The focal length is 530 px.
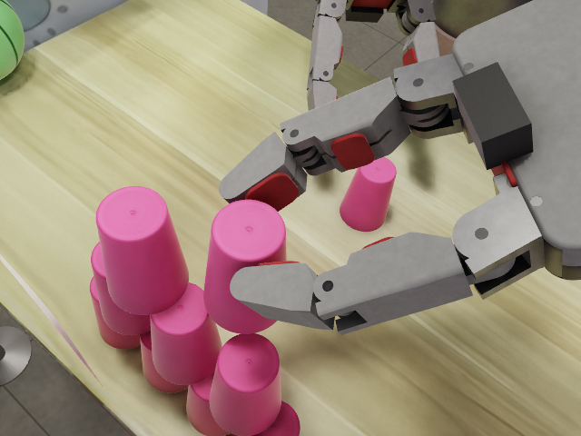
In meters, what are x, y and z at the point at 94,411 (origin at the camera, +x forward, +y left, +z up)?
(1.197, 0.446, -0.440)

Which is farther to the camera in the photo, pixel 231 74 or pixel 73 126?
pixel 231 74

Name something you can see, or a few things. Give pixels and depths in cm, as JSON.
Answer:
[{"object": "pink cup", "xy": [148, 261], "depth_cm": 33.1}]

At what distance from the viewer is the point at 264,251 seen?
29.6 centimetres

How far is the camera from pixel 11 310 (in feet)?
1.79

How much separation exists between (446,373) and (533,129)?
366 mm

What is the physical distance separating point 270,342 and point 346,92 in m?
0.52

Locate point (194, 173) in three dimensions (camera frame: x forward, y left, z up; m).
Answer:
(0.675, 0.123, 0.057)

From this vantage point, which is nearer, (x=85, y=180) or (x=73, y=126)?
(x=85, y=180)

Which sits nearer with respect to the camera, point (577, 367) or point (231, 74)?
point (577, 367)

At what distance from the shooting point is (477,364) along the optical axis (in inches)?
22.07

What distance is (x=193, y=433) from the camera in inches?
19.43

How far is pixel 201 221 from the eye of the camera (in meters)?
0.63

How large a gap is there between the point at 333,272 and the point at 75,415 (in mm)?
1134

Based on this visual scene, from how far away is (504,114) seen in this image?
0.24 meters

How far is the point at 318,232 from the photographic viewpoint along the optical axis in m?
0.64

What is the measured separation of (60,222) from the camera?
2.014 feet

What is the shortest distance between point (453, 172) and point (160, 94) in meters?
0.43
